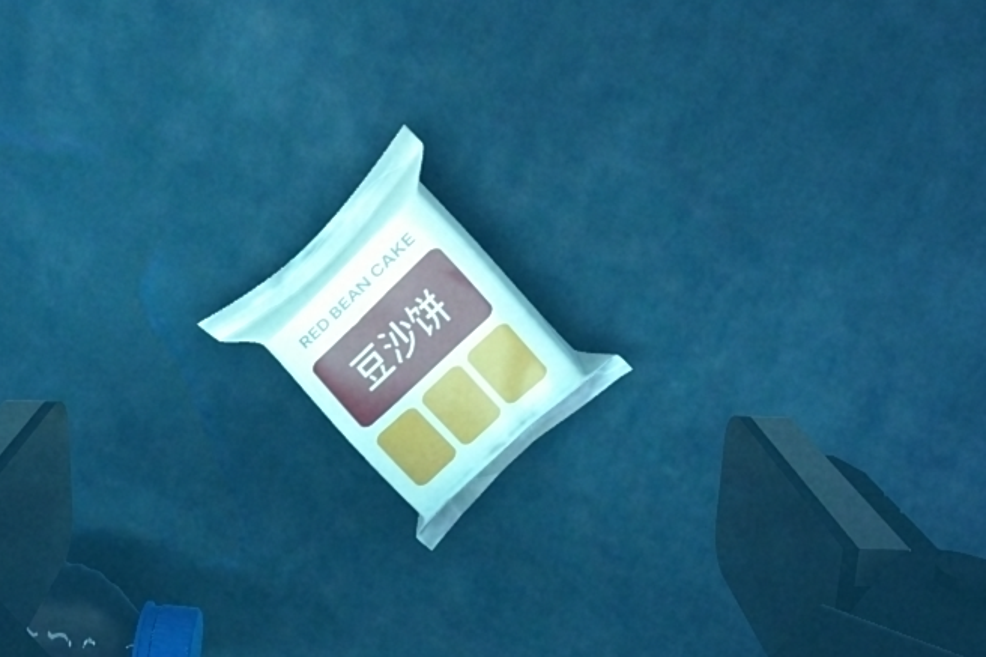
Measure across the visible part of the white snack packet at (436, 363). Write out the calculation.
Real span ≈ 10.0 cm
Edge pixels: (315, 238), (521, 450)
Span in the image = √((521 − 315)² + (450 − 238)²) = 296 px
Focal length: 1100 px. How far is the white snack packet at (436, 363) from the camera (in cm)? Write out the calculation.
Depth = focal length × real span ÷ span in the image = 1100 × 10.0 ÷ 296 = 37.2 cm
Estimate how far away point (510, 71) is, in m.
0.359
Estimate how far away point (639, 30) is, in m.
0.356
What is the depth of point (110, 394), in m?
0.384
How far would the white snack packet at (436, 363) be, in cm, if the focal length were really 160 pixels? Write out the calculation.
Depth = focal length × real span ÷ span in the image = 160 × 10.0 ÷ 296 = 5.4 cm
